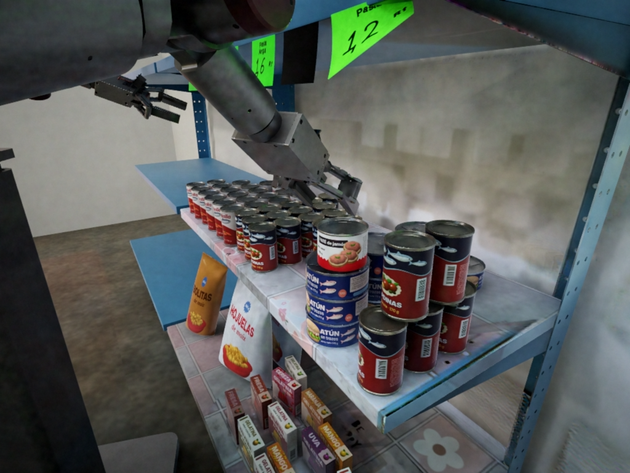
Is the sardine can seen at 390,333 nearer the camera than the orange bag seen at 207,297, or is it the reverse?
the sardine can

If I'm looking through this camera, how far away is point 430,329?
approx. 41.6 cm

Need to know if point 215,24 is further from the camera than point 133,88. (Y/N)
N

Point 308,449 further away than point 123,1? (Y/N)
Y

